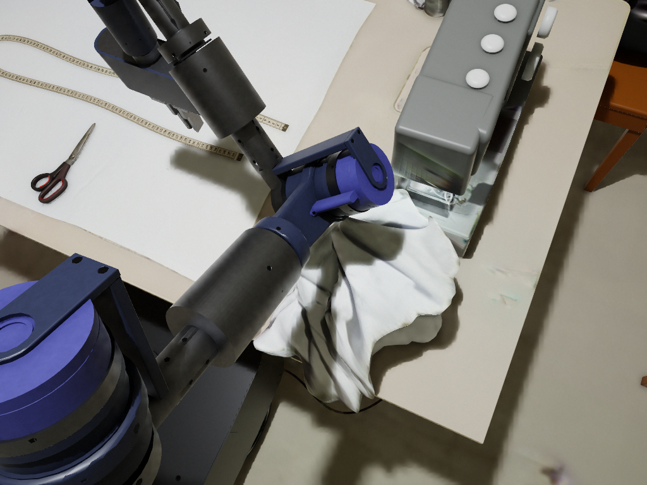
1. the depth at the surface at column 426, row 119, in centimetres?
67.4 centimeters
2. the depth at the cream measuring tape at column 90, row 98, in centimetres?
111.2 centimeters
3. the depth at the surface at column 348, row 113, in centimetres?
102.6 centimeters
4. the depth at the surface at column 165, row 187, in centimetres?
101.5 centimeters
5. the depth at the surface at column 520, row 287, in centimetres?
86.7 centimeters
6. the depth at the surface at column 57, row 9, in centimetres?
121.9 centimeters
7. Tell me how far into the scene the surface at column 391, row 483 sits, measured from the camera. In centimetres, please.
152.5 centimeters
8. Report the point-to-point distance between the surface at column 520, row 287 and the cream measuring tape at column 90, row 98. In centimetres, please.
94.4 centimeters
